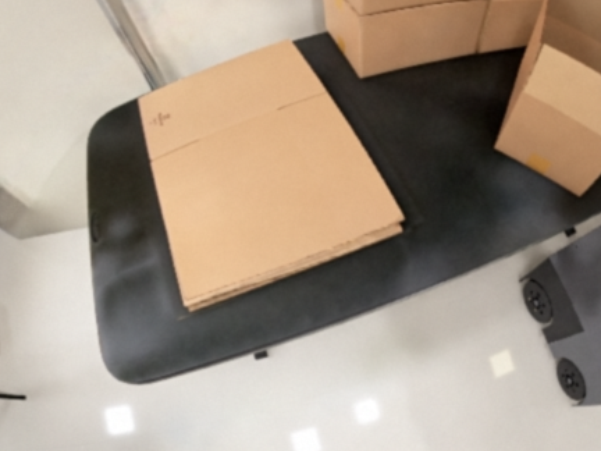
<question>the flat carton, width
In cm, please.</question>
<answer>44.0 cm</answer>
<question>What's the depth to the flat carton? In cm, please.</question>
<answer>82.2 cm</answer>
